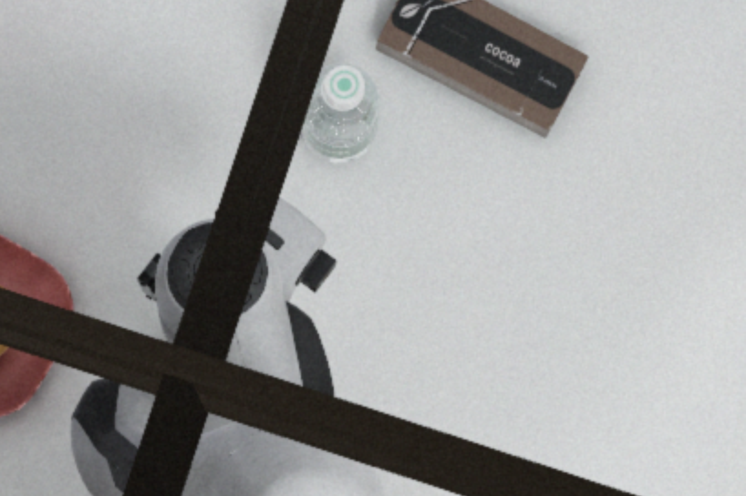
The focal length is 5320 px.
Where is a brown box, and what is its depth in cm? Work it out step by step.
Pixel: (486, 44)
Edges: (394, 6), (567, 96)
Size in the image = √((567 - 394)² + (96 - 6)²) = 195 px
Physical size ≈ 14.9 cm
Distance from the camera = focal length × physical size / size in the image = 5320 × 14.9 / 195 = 406.5 cm
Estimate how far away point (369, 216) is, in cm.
408.0
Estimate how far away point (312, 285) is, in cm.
378.3
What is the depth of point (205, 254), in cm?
202.7
